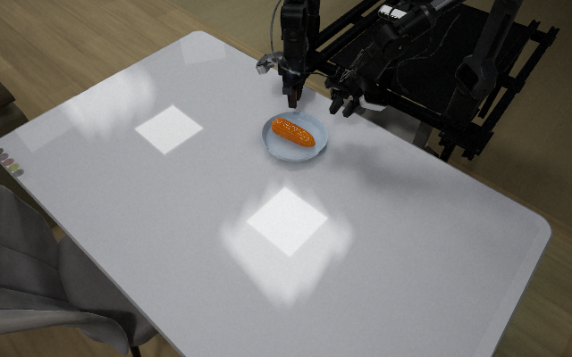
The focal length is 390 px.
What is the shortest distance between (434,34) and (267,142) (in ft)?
2.921

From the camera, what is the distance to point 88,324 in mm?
807

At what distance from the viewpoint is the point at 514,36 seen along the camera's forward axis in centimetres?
151.3

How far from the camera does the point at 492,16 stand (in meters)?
0.901

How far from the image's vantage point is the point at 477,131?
3.767 feet

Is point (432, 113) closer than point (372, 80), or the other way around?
point (372, 80)

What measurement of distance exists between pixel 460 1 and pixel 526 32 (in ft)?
2.933

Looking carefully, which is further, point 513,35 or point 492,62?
point 513,35

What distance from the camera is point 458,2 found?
81.8 cm

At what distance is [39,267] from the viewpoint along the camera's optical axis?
3.418 feet

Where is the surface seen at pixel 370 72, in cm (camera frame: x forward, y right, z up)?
(90.6, 19.4, 24.3)

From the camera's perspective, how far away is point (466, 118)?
109.9 cm

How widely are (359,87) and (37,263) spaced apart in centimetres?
94.4

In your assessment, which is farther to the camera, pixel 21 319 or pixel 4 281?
pixel 4 281

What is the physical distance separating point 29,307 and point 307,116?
0.803 meters

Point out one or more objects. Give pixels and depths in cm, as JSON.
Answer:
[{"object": "orange corn", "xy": [291, 135], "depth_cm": 104.0}]

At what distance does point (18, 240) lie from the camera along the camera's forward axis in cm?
99.5

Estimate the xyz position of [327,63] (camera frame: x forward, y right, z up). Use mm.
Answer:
(1401, 148, 408)
